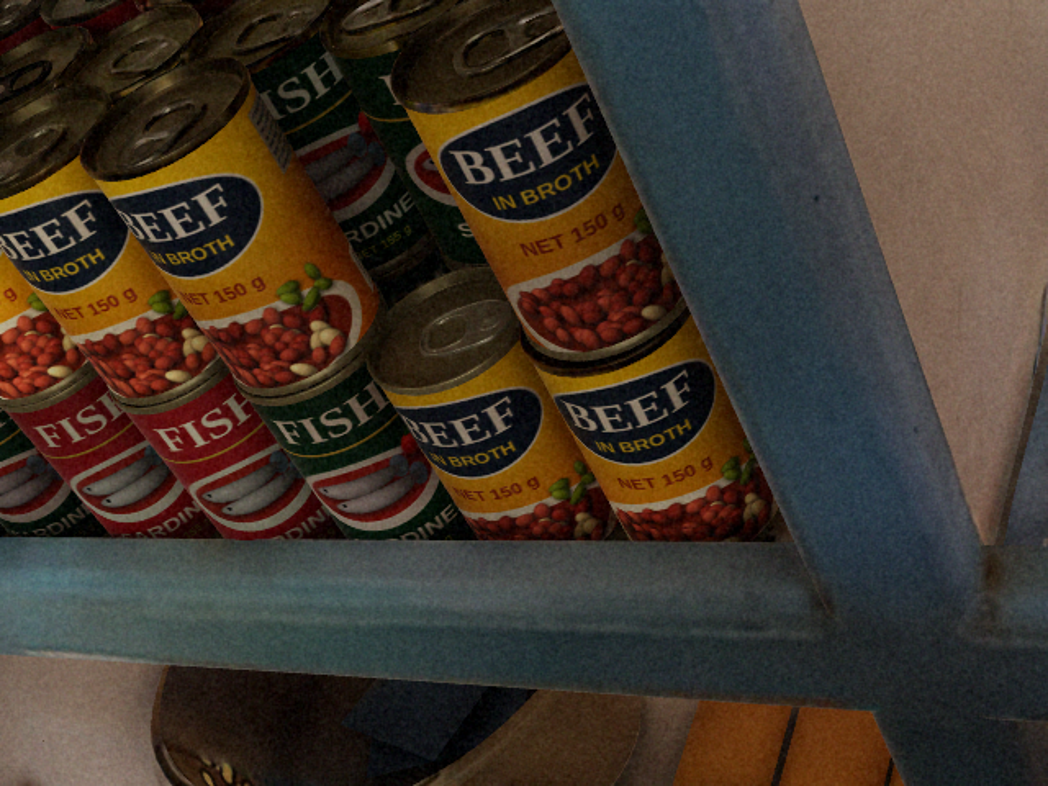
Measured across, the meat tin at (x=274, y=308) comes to 5.0 centimeters.
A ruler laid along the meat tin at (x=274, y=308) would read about 10.1 centimeters.
